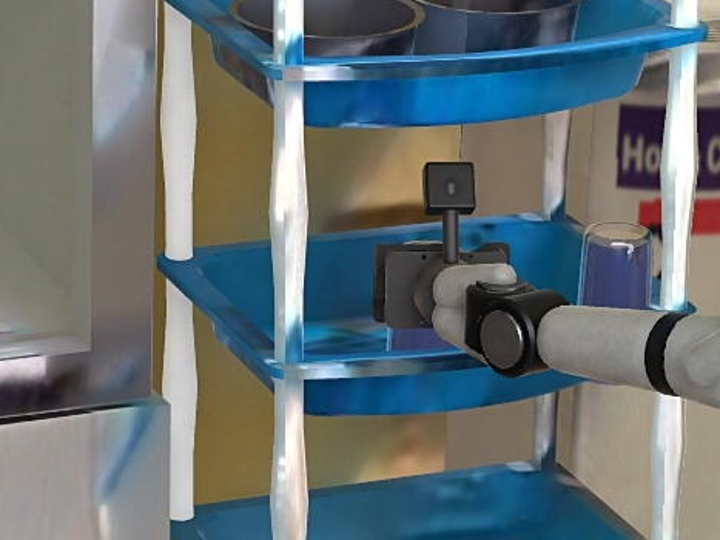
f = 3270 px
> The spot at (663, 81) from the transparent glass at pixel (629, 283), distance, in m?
0.27m.
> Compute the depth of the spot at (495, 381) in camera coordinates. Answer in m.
2.85m.
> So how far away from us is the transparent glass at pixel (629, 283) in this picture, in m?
2.89m.
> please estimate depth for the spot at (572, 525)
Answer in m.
3.15m.
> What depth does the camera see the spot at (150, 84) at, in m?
2.81m.
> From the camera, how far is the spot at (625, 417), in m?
3.20m.
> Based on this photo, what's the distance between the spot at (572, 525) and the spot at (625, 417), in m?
0.13m.
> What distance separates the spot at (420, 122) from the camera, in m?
2.75m.
